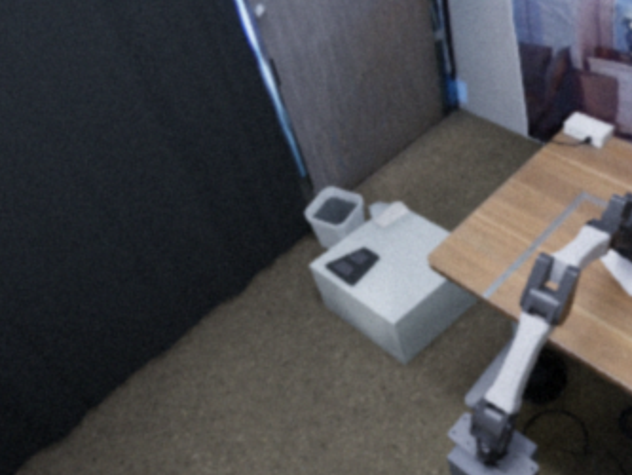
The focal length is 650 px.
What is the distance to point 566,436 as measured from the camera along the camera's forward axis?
2.21 meters

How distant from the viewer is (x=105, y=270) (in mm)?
2517

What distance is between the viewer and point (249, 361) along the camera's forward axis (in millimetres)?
2790

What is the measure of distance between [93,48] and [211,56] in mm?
406

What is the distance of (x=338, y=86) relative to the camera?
2.88 metres

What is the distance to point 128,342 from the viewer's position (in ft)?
9.07

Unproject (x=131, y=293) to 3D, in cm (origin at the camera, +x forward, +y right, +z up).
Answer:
(263.8, -68.0, -20.4)

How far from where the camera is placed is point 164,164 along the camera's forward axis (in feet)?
8.03

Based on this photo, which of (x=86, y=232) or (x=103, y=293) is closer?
(x=86, y=232)

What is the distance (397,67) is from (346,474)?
71.47 inches

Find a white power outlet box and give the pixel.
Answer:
(600, 132)

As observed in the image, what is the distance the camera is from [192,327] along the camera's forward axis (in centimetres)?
299.1

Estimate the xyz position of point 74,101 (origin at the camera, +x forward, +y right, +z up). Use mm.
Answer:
(2155, -739, 432)

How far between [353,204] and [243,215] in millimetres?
514

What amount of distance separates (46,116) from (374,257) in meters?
1.23

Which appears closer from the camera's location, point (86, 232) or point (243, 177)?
point (86, 232)

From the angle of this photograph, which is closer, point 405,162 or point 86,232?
point 86,232

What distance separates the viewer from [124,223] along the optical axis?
8.150ft
